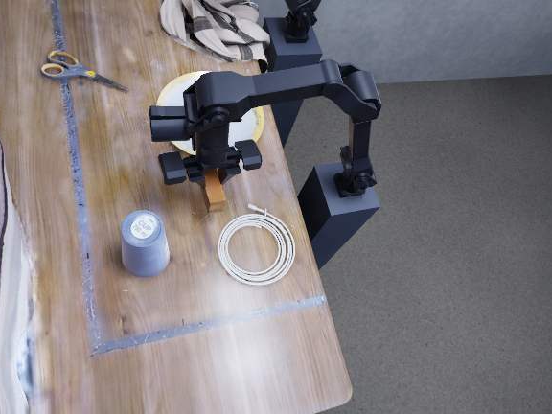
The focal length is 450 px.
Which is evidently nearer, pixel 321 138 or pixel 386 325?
pixel 386 325

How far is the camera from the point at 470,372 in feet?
6.215

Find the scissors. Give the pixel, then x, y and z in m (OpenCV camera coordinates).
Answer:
[79,67], at (-0.460, -0.328, 1.096)

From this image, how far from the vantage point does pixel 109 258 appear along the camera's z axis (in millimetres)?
936

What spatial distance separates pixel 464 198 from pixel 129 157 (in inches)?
71.46

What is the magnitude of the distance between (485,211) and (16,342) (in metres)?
2.136

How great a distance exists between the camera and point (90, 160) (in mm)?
1017

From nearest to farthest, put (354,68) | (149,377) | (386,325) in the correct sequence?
(354,68), (149,377), (386,325)

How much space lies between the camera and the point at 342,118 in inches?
92.23

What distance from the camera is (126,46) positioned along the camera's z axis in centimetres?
116.7

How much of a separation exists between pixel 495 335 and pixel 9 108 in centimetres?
202.6

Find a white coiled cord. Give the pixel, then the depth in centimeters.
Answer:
(222, 255), 97.9 centimeters

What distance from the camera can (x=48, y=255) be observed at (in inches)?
36.03

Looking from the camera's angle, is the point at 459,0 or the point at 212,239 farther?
the point at 459,0

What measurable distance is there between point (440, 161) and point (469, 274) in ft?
2.067

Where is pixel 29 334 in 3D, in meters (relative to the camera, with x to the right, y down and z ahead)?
(-0.443, 0.231, 0.850)

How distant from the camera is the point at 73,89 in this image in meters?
1.083

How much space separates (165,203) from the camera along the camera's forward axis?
39.73 inches

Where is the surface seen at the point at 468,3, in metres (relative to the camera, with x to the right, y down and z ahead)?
(0.924, -0.981, 2.095)
